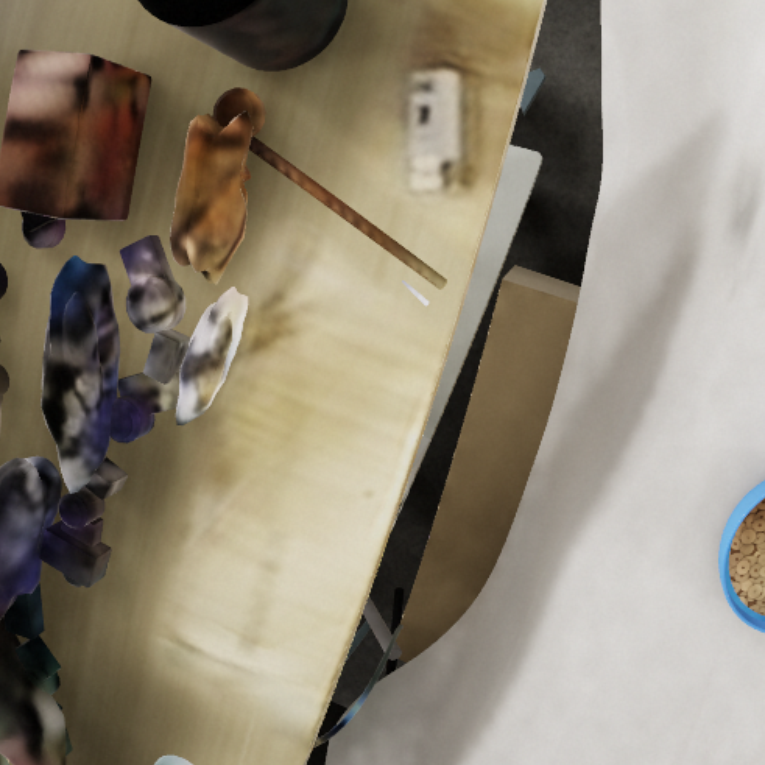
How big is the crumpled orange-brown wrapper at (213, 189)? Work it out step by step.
Actual size ≈ 7.2 cm
Endpoints: (201, 272), (223, 128)
Apparent size = sqrt((223 - 201)^2 + (272 - 128)^2) = 146 px
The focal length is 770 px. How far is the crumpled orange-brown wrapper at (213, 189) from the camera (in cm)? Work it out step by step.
Depth = focal length * actual size / apparent size = 770 * 7.2 / 146 = 38.0 cm
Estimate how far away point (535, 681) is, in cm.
43.6
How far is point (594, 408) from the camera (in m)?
0.544
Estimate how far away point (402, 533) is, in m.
1.195
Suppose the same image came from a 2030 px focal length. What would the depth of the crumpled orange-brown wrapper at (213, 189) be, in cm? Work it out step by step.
Depth = focal length * actual size / apparent size = 2030 * 7.2 / 146 = 100.1 cm
